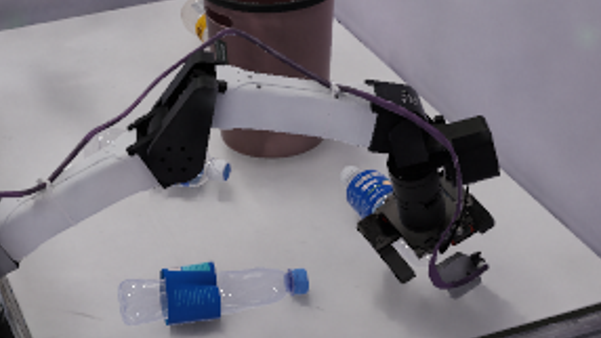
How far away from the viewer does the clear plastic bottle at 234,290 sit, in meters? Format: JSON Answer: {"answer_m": 1.61}
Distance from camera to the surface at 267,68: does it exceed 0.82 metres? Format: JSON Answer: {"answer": true}
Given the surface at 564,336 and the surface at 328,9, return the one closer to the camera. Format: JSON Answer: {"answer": "surface at 564,336"}
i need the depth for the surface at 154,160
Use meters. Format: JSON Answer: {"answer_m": 1.45}
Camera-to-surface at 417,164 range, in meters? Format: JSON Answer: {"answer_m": 1.52}
